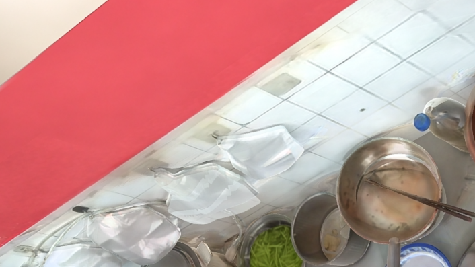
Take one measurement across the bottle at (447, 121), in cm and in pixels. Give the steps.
Real size: about 8.4 cm
Opposite edges: (440, 138), (457, 101)
Size in the image = sqrt((457 - 440)^2 + (138 - 101)^2) = 41 px
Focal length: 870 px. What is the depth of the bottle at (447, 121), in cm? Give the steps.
Depth = focal length * real size / size in the image = 870 * 8.4 / 41 = 178.2 cm
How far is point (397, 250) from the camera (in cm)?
178.0
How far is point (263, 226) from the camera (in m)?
2.132
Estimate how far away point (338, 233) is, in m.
2.019
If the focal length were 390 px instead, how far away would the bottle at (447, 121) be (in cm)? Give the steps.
Depth = focal length * real size / size in the image = 390 * 8.4 / 41 = 79.9 cm
